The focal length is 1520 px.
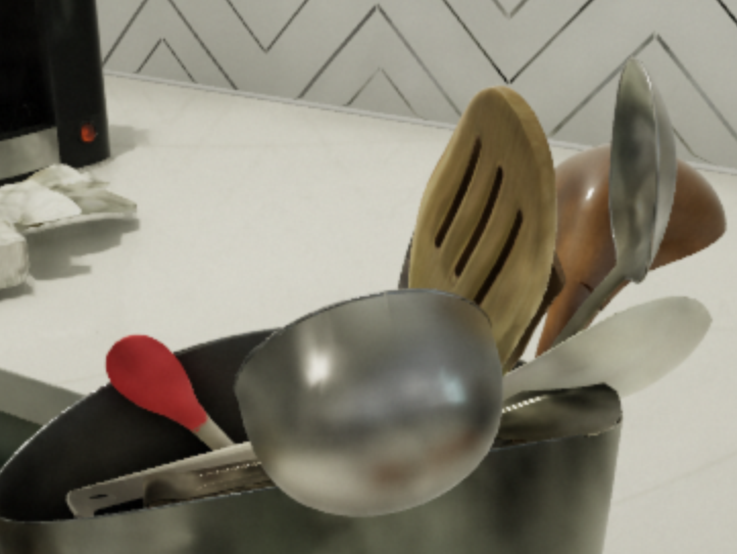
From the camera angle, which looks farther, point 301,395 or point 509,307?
point 509,307

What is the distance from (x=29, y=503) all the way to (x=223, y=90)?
1159 mm

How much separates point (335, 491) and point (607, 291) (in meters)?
0.181

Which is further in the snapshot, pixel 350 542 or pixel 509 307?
pixel 350 542

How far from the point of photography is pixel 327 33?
1.536 meters

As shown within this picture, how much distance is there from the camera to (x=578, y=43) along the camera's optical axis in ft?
4.472

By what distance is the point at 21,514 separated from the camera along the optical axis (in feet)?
1.667

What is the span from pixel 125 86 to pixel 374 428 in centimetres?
137.8

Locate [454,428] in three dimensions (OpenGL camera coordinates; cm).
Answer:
(2.0, -3.5, -35.6)

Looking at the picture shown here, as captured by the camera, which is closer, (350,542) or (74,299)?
(350,542)

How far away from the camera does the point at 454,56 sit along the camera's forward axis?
1449 millimetres

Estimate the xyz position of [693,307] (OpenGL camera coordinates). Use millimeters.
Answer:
(104, -10, -484)

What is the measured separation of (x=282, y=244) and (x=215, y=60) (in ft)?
1.767

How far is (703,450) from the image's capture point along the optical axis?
0.803m

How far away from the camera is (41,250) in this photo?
3.780 ft

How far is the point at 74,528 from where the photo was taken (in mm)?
452

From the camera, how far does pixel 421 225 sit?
0.426 meters
